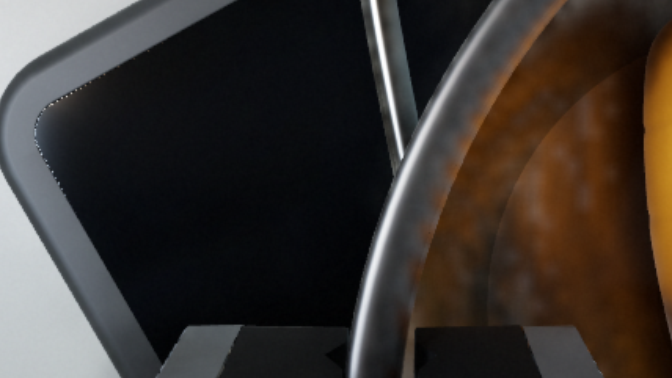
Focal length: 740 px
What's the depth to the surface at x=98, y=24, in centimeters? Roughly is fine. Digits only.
12

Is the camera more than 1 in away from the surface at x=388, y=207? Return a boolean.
true

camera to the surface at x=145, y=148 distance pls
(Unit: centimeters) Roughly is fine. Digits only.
11

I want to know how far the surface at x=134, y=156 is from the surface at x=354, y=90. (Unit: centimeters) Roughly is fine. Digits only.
3

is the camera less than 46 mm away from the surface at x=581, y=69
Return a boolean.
false

